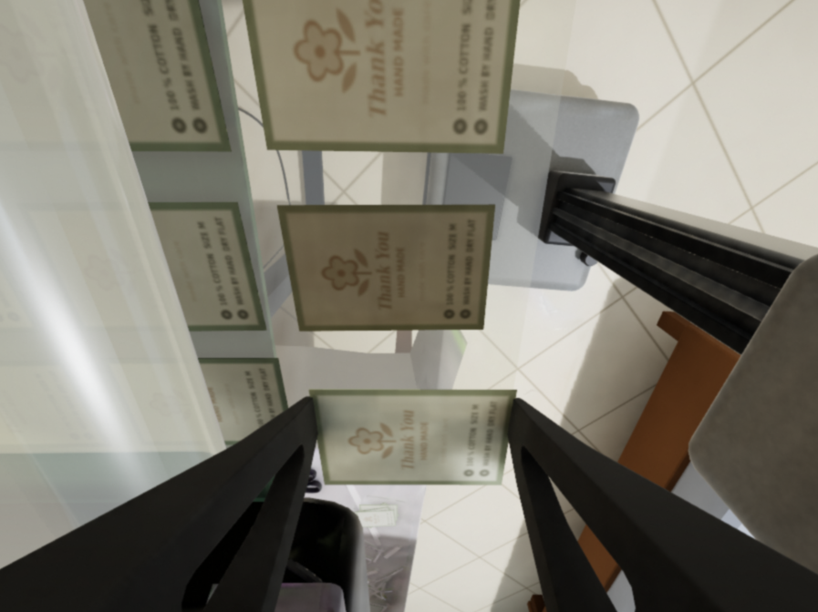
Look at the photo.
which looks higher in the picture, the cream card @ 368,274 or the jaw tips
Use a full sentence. The cream card @ 368,274 is higher in the picture.
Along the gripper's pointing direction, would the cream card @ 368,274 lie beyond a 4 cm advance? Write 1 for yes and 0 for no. 0
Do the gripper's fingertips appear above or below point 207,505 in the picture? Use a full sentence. The gripper's fingertips appear above point 207,505 in the picture.
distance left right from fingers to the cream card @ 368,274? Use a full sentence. Measured left/right from the fingertips, the cream card @ 368,274 sits 1.4 cm to the left.
